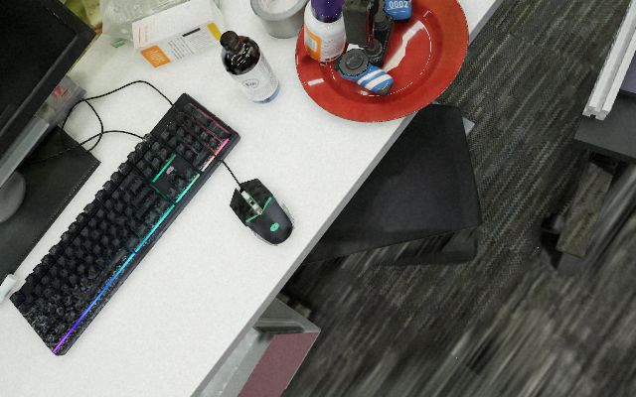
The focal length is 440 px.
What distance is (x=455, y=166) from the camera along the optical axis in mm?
1248

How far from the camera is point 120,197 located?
699 mm

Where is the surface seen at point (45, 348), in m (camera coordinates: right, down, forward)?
(-0.428, 0.236, 0.692)

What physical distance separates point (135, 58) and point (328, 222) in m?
0.48

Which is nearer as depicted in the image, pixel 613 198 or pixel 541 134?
pixel 613 198

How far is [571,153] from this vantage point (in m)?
1.27

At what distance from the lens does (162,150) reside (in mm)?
698

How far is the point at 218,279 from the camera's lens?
65.1 cm

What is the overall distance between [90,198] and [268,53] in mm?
388

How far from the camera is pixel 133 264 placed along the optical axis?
0.68 m

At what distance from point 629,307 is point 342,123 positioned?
982 mm

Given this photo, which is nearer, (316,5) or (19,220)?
(316,5)

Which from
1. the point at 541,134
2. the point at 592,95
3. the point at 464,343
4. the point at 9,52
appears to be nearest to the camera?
the point at 592,95

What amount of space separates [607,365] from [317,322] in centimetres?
76.6

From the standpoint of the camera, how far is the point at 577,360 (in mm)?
1134

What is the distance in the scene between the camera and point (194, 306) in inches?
25.54

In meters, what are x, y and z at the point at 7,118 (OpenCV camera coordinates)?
(-0.446, -0.115, 0.633)
